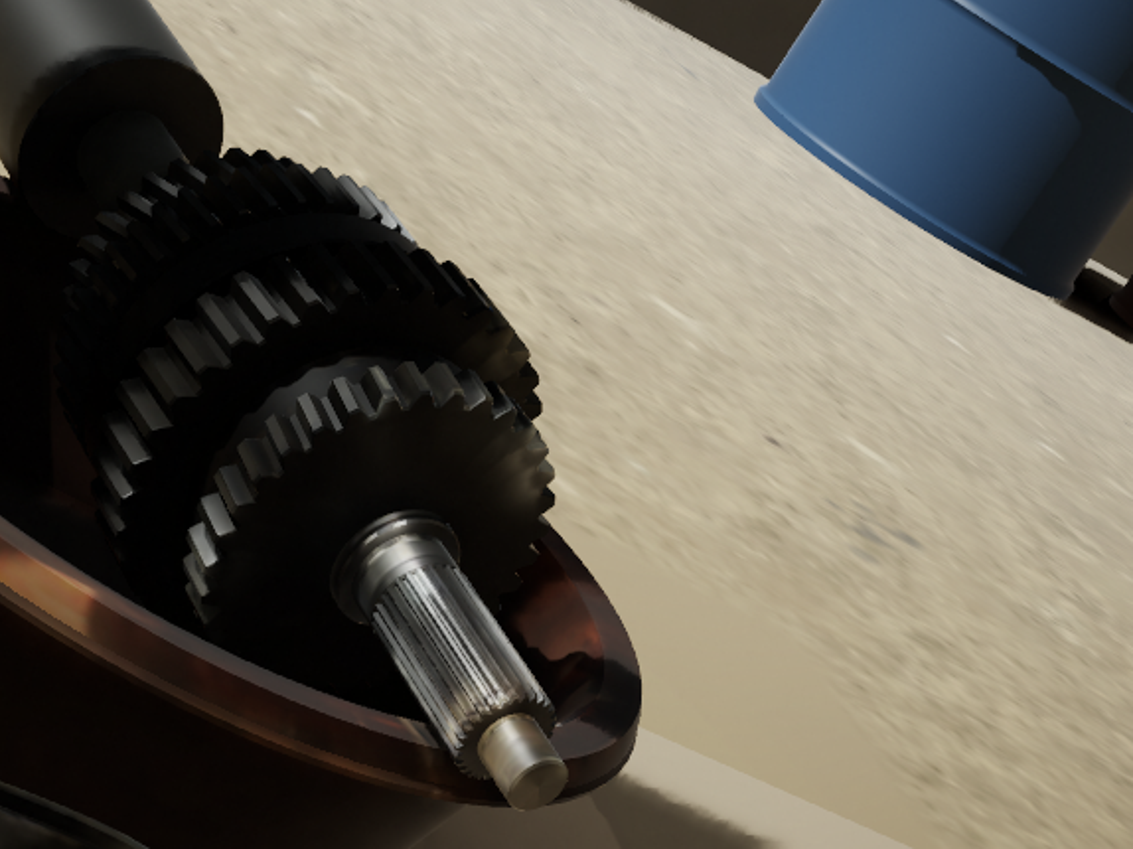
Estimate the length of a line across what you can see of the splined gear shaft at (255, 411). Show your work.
Real span ~ 17.0 cm
Edges: (119, 566), (411, 235)
Apparent span = sqrt((411 - 119)**2 + (566 - 235)**2) = 441 px
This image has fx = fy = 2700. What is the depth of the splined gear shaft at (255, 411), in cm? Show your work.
Depth = focal length * real span / apparent span = 2700 * 17.0 / 441 = 104.1 cm
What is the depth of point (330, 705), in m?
0.92
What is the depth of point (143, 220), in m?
1.08
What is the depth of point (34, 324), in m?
1.25
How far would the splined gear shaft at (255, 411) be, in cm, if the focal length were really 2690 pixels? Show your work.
Depth = focal length * real span / apparent span = 2690 * 17.0 / 441 = 103.7 cm
